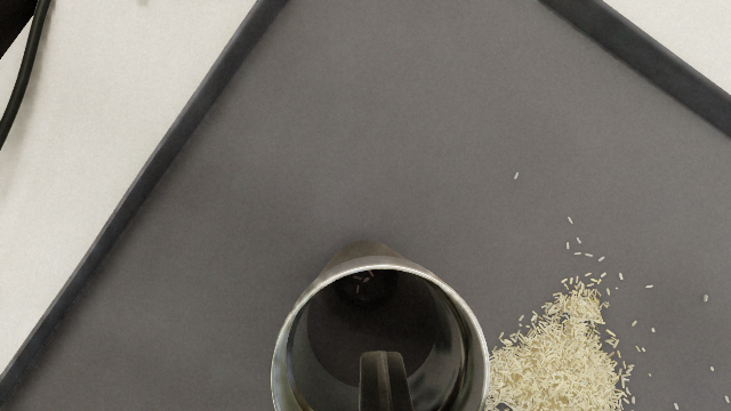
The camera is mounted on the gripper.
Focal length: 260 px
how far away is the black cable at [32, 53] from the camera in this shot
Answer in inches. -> Approximately 8.5 in.
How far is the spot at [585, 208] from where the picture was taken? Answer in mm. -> Somewhere near 239 mm.
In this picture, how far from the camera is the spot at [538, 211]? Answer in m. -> That's 0.237 m.
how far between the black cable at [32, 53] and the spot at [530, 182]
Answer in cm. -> Approximately 43.5 cm.
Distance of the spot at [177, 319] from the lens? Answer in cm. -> Its depth is about 22.1 cm.
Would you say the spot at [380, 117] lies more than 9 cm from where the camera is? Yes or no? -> Yes.
